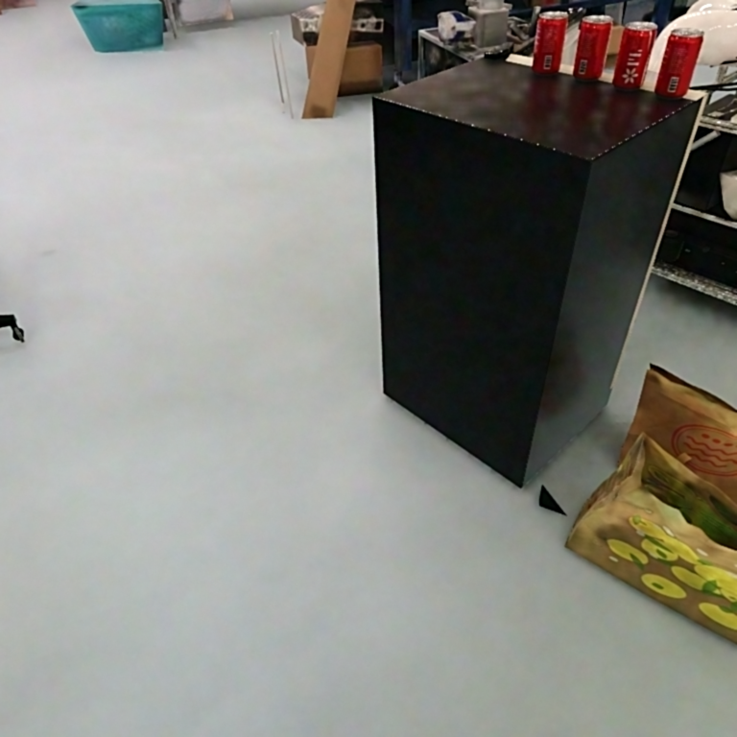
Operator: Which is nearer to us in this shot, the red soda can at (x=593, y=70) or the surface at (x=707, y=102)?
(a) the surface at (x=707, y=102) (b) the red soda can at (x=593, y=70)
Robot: (b) the red soda can at (x=593, y=70)
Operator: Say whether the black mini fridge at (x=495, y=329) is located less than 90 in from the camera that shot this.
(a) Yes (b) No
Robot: (a) Yes
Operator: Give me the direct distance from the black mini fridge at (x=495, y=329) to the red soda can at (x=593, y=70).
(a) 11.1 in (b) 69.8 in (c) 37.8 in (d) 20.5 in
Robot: (d) 20.5 in
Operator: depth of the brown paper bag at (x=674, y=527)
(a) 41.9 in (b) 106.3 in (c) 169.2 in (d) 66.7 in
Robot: (a) 41.9 in
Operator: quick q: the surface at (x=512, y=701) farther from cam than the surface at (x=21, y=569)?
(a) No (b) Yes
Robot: (a) No
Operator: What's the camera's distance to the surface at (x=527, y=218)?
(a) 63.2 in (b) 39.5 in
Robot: (b) 39.5 in
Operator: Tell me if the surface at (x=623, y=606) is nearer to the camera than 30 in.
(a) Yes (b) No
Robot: (b) No
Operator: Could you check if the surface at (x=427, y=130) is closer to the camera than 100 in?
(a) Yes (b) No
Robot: (a) Yes
